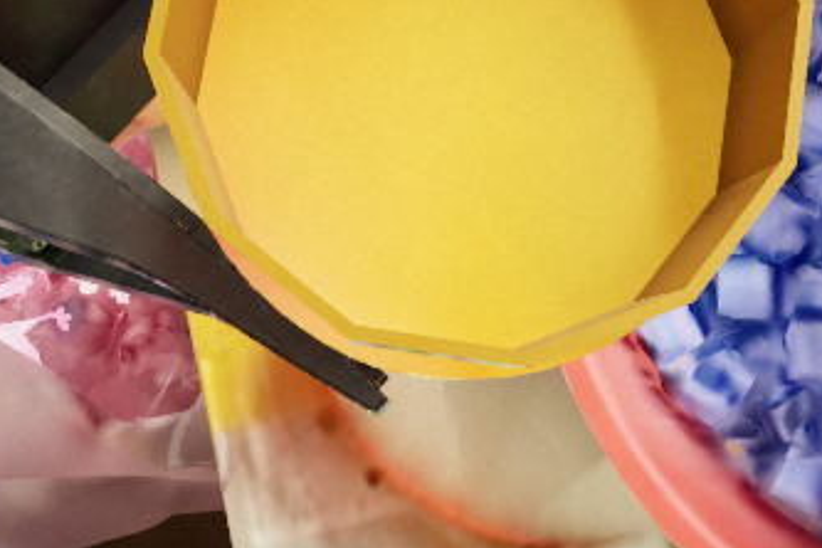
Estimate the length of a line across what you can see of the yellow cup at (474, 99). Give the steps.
True size ~ 6.2 cm
Endpoints: (160, 99), (801, 99)
Apparent size = 801 - 160 = 641 px
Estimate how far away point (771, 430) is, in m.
0.264
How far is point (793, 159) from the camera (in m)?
0.104
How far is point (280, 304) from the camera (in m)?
0.118
